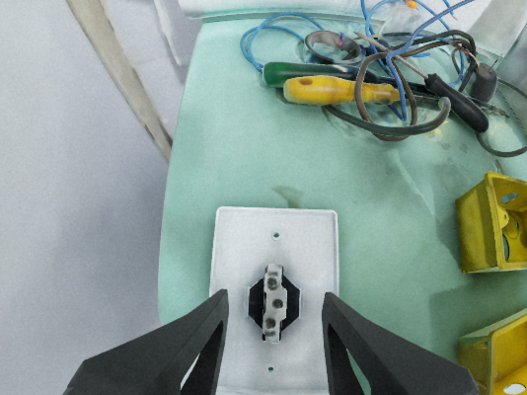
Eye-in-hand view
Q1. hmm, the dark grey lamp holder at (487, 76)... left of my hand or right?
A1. right

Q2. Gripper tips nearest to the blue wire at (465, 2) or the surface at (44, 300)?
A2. the blue wire at (465, 2)

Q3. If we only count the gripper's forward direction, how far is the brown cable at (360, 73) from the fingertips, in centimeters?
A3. 11.2cm

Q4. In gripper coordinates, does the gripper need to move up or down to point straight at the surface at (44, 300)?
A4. down

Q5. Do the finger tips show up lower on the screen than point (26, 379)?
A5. no

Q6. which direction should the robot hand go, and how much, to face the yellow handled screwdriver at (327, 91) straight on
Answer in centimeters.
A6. 3.8cm to the right / 10.1cm up

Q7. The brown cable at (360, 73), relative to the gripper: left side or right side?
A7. right

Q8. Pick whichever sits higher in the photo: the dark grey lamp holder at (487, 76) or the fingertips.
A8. the dark grey lamp holder at (487, 76)

